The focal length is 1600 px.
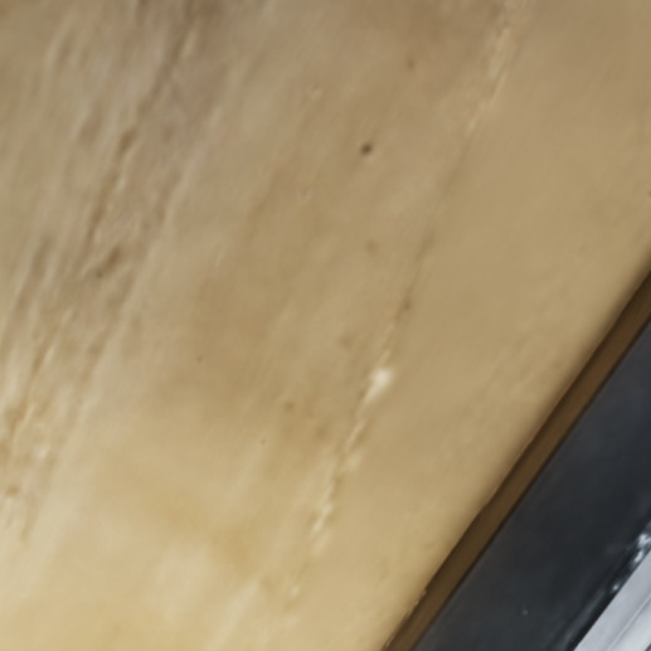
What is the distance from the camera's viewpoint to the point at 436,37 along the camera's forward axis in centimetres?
27.9

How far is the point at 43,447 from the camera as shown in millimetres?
312

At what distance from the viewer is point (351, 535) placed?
12.63 inches

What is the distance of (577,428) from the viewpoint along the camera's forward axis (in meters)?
0.295

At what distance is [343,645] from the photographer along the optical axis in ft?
1.088

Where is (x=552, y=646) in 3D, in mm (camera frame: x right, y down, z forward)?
(45, 63, 313)

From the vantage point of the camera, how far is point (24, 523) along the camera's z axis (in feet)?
1.047

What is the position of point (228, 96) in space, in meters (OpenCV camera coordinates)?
(-0.017, -0.040, 0.284)

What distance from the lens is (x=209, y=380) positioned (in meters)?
0.307

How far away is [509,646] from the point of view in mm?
313

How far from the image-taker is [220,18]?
278 mm

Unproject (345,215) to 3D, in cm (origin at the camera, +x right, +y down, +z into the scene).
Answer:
(0.4, -2.0, 29.3)
